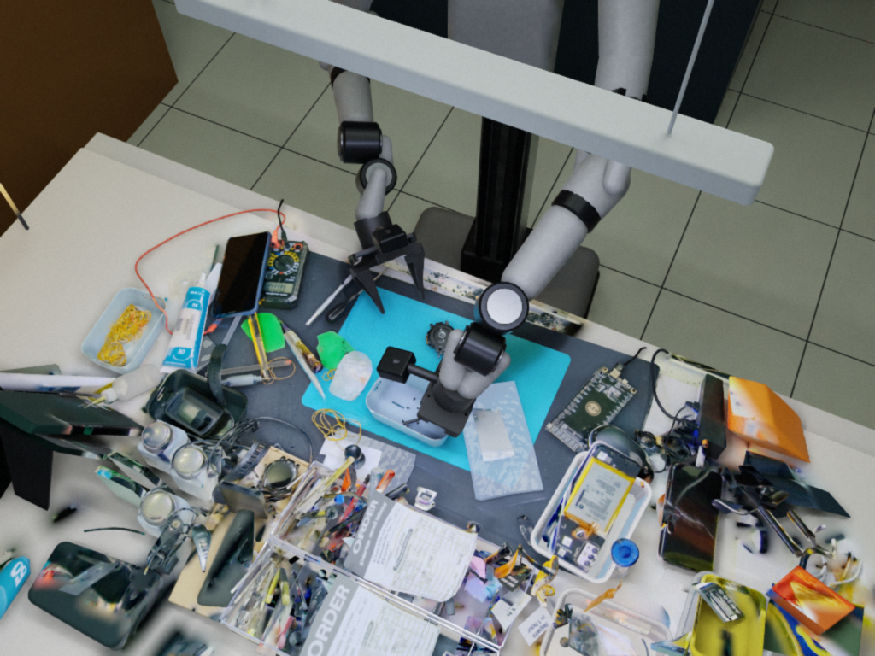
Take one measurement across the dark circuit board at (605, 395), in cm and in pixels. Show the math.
Physical span ~ 6.8 cm
Opposite edges: (586, 380), (621, 409)
Span in pixels = sqrt((621 - 586)**2 + (409 - 380)**2) = 45 px
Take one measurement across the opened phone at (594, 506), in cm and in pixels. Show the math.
Physical span ~ 7.6 cm
Opposite edges: (565, 491), (615, 517)
Span in pixels = sqrt((615 - 565)**2 + (517 - 491)**2) = 56 px
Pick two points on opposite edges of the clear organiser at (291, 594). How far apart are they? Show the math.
Physical span ~ 12.4 cm
Opposite edges: (255, 643), (299, 552)
Span in pixels = sqrt((299 - 255)**2 + (643 - 552)**2) = 101 px
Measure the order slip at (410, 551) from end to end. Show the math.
Physical span ~ 15.2 cm
Opposite edges: (358, 529), (464, 575)
Span in pixels = sqrt((464 - 358)**2 + (575 - 529)**2) = 116 px
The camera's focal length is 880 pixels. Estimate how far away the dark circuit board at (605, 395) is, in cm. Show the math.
Distance = focal length * physical span / span in pixels = 880 * 6.8 / 45 = 133.0 cm
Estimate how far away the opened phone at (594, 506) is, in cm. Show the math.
Distance = focal length * physical span / span in pixels = 880 * 7.6 / 56 = 119.4 cm
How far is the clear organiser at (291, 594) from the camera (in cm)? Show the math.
Distance = focal length * physical span / span in pixels = 880 * 12.4 / 101 = 108.0 cm
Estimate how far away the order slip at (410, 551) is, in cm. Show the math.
Distance = focal length * physical span / span in pixels = 880 * 15.2 / 116 = 115.3 cm
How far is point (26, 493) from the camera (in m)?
1.241
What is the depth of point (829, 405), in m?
2.184
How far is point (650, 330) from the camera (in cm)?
229.4
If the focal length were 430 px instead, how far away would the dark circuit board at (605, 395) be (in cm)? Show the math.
Distance = focal length * physical span / span in pixels = 430 * 6.8 / 45 = 65.0 cm
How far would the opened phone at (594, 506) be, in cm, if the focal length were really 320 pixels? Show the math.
Distance = focal length * physical span / span in pixels = 320 * 7.6 / 56 = 43.4 cm
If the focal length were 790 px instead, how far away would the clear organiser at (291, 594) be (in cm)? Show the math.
Distance = focal length * physical span / span in pixels = 790 * 12.4 / 101 = 97.0 cm
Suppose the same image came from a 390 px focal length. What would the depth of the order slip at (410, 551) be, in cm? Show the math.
Distance = focal length * physical span / span in pixels = 390 * 15.2 / 116 = 51.1 cm
